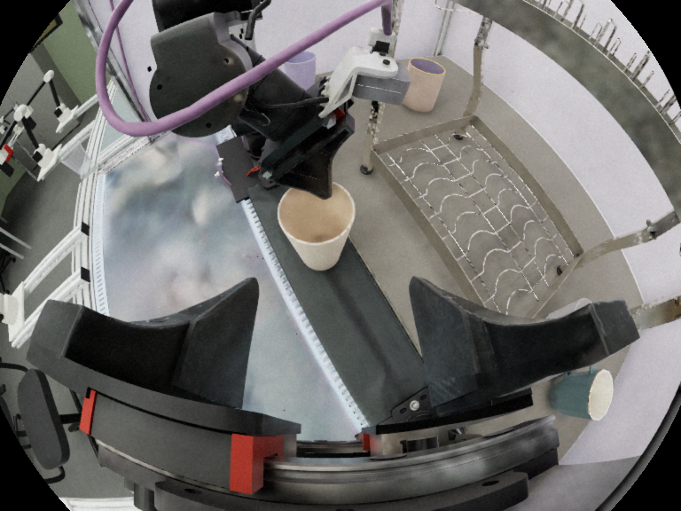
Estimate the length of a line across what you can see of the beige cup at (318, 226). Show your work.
Real span ≈ 7.6 cm
Edge pixels: (284, 233), (353, 221)
Span in the image = √((353 - 284)² + (233 - 221)²) = 70 px
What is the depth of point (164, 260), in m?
0.39
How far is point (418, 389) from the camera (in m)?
0.33
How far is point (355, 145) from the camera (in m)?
0.49
